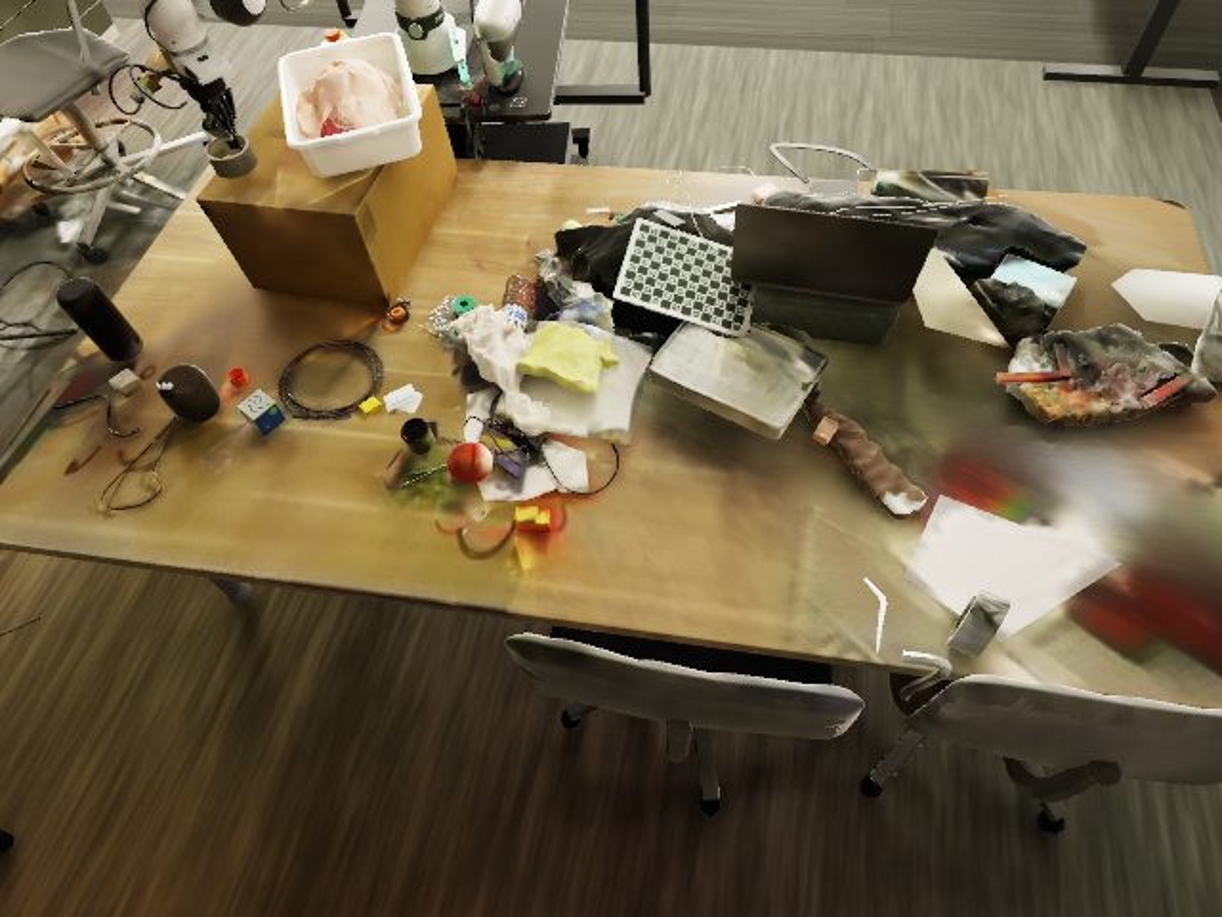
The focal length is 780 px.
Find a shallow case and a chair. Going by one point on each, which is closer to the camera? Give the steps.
Shallow case: at (726, 386), depth ≈ 147.7 cm
Chair: at (1142, 747), depth ≈ 103.6 cm
Comparison: 103.6 < 147.7
Answer: chair
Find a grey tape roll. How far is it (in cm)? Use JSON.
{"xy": [212, 153], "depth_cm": 160.2}
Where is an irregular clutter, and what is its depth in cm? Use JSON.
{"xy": [1119, 360], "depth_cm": 149.3}
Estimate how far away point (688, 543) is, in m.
1.396
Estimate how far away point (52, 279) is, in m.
2.955
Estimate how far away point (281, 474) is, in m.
1.536
